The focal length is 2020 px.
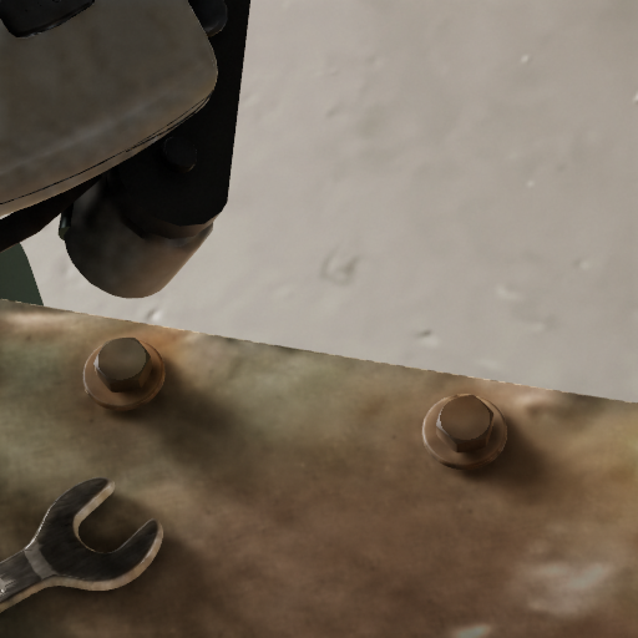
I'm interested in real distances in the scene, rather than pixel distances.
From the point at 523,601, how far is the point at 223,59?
0.17m

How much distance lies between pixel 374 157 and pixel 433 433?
135.5 cm

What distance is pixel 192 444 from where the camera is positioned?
573 millimetres

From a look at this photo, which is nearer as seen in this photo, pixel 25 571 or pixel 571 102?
pixel 25 571

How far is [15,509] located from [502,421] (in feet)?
0.46

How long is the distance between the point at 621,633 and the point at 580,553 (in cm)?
2.5

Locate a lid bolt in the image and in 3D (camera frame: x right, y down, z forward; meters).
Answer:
(131, 357), at (-0.054, 0.011, 0.579)

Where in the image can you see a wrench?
[40, 570]

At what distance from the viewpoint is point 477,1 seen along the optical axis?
199.9cm

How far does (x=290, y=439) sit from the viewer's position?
572mm

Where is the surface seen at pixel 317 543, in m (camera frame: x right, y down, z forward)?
(-0.001, 0.062, 0.554)

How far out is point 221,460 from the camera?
570 mm

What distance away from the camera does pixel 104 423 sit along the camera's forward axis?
1.897 ft

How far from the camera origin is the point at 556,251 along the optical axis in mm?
1832

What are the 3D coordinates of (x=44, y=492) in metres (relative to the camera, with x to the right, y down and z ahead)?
(-0.077, 0.049, 0.567)

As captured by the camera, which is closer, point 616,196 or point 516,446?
point 516,446

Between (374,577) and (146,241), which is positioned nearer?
(146,241)

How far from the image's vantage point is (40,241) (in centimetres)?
190.0

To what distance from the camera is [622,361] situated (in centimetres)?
176.4
